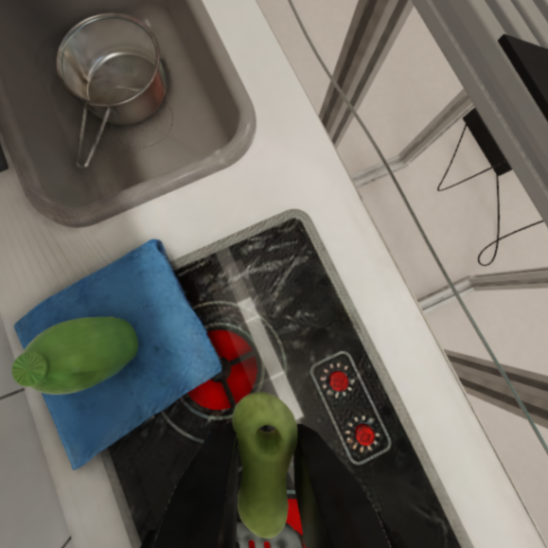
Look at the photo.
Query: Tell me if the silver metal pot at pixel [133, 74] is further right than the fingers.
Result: No
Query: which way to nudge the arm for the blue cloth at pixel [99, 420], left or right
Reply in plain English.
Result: Left, judging by the image.
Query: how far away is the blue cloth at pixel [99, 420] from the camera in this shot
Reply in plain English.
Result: The blue cloth at pixel [99, 420] sits about 12.8cm away.
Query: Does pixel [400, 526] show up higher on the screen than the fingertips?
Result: No.
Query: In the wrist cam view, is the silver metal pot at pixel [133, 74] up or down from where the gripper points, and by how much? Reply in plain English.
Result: Looks like 30.3cm up.
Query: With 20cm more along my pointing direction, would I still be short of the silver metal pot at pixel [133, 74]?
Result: No
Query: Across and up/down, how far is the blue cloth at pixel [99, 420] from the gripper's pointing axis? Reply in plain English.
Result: To center the blue cloth at pixel [99, 420] on the tool axis, the gripper moves 10.0cm left and 1.3cm down.
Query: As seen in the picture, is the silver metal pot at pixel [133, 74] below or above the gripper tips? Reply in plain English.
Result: In the picture, the silver metal pot at pixel [133, 74] is above the gripper tips.
